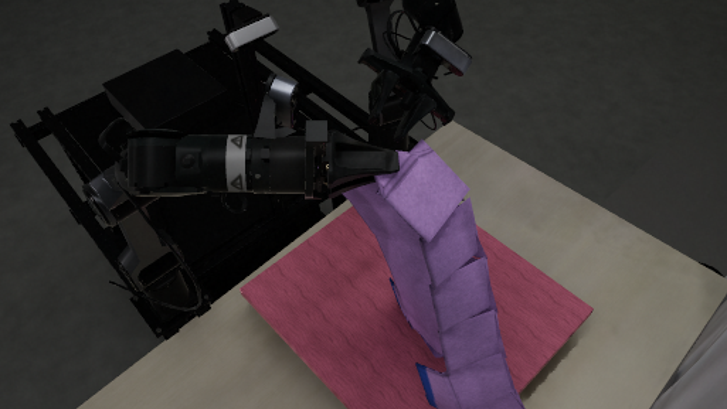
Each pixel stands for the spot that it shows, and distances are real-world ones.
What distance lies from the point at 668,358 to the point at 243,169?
0.895 metres

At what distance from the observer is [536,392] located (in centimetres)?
102.0

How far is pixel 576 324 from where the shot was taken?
99.0 cm

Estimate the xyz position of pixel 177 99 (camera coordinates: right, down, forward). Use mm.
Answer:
(-476, -269, 1472)

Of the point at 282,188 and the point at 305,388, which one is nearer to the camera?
the point at 282,188

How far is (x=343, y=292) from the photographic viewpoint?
3.440ft

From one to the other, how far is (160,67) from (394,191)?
3.942ft

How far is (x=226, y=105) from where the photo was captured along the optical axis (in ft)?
4.985

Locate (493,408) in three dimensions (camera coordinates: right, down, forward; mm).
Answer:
(183, 286, 814)

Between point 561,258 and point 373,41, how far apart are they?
599 millimetres

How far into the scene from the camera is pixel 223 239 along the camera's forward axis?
1.263m

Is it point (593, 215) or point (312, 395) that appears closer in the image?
point (312, 395)

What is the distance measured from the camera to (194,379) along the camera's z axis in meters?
1.059

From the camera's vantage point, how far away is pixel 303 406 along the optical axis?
1020 mm

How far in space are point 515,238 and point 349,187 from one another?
73.7 cm

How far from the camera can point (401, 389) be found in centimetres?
92.8

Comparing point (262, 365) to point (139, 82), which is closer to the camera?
point (262, 365)

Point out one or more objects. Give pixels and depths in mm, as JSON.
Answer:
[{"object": "polo shirt", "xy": [440, 310], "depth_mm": 683}]
